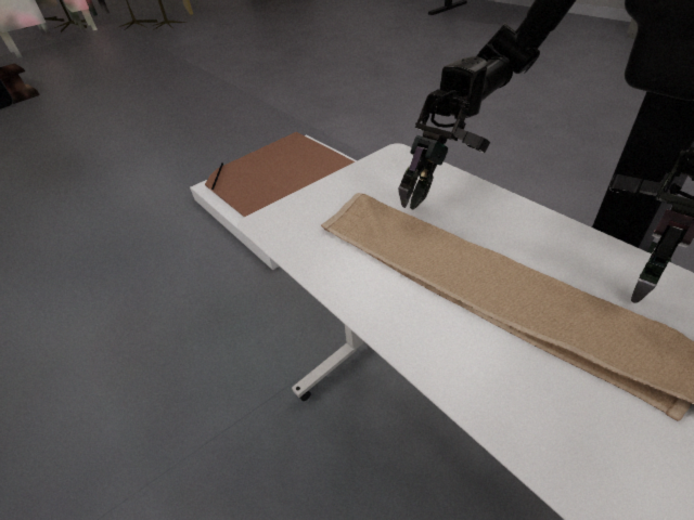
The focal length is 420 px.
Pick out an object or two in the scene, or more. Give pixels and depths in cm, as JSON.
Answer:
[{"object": "long tan towel", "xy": [408, 243], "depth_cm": 97.8}]

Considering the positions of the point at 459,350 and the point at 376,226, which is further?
the point at 376,226

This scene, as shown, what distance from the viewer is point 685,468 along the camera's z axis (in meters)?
0.598

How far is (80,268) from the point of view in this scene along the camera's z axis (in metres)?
2.244

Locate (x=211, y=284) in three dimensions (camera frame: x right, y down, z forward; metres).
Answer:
(-0.659, 0.119, 2.073)

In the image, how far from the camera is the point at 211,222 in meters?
2.444

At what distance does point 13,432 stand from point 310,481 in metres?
1.146

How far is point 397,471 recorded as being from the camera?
4.496 ft

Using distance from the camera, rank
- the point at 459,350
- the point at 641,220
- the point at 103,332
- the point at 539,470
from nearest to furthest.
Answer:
the point at 539,470 → the point at 459,350 → the point at 641,220 → the point at 103,332

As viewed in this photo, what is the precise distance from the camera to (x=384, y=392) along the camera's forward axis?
5.175 ft

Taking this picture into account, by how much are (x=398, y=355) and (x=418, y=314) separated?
10.5 cm

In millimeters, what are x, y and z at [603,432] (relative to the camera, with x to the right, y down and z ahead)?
(388, 261, 642)

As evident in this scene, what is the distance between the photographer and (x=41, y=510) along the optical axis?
4.502ft

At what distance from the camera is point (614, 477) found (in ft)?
1.955

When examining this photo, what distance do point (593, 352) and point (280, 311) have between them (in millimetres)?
1391

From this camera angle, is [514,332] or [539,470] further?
[514,332]

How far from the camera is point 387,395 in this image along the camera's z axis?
1567 mm

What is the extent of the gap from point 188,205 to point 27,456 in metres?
1.508
